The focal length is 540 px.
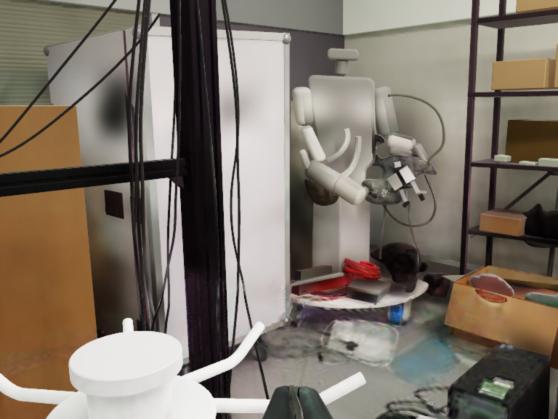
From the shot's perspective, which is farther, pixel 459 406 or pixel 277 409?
pixel 459 406

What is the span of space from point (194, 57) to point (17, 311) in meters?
1.026

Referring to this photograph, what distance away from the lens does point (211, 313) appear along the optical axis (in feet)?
4.618

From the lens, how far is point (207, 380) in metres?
1.431

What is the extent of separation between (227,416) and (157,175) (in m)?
0.582

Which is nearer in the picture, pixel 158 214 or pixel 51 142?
pixel 51 142

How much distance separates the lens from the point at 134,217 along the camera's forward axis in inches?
47.11

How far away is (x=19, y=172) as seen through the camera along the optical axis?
3.552 ft

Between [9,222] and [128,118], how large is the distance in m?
0.788

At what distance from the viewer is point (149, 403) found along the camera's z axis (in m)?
0.118

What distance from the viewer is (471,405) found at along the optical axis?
1.471m

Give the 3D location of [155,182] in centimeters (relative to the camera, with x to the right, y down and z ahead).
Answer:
(-45.3, -10.0, 199.2)

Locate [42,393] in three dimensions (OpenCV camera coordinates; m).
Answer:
(-0.061, 0.047, 0.140)

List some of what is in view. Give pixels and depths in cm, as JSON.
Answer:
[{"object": "white hook stand", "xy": [102, 377], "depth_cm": 11.2}]

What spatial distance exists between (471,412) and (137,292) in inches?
37.45

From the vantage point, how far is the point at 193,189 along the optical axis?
4.432ft

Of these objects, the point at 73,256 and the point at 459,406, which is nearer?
the point at 459,406

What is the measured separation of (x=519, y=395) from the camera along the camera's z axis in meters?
1.476
